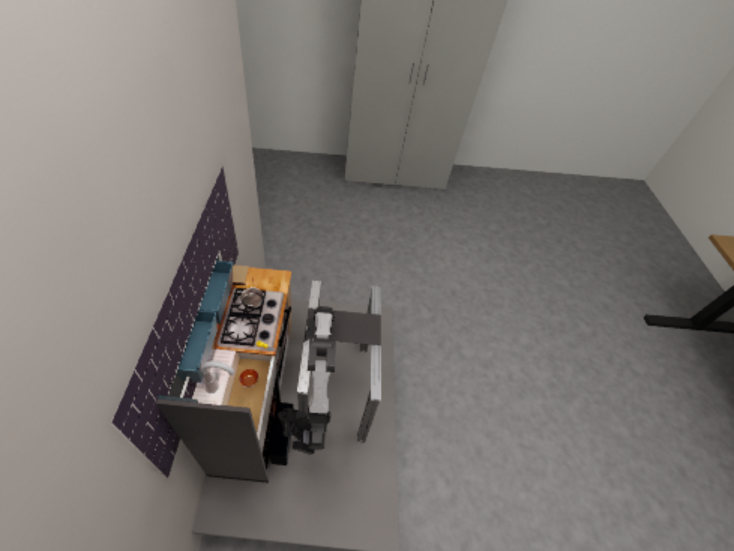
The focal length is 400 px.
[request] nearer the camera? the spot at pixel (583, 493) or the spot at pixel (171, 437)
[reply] spot at pixel (171, 437)
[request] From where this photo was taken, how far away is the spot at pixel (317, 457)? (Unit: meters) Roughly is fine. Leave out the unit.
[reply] 1.9
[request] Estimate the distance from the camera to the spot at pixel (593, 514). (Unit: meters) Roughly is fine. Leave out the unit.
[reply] 2.1
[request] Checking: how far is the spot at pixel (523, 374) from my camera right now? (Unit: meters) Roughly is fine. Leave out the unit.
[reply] 2.6
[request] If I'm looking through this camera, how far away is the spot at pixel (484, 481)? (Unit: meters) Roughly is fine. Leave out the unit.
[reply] 2.1
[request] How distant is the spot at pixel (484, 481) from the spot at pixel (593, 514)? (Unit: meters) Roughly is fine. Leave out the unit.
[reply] 0.5
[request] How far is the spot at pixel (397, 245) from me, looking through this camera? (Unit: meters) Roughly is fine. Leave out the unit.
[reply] 3.2
